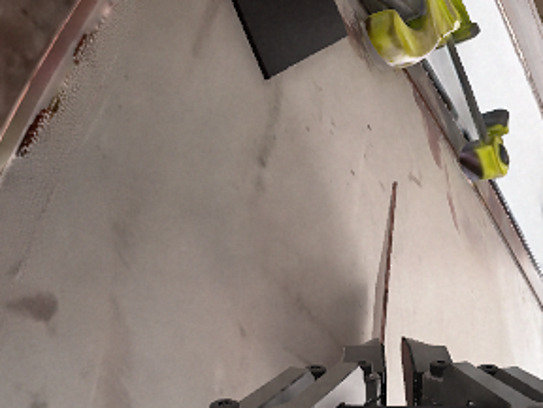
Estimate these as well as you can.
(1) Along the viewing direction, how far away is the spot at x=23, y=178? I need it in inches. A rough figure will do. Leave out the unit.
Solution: 7
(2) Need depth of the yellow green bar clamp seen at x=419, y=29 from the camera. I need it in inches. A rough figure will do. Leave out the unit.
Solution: 17
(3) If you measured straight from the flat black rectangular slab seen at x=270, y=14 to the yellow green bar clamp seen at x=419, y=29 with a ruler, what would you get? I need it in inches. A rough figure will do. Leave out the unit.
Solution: 7
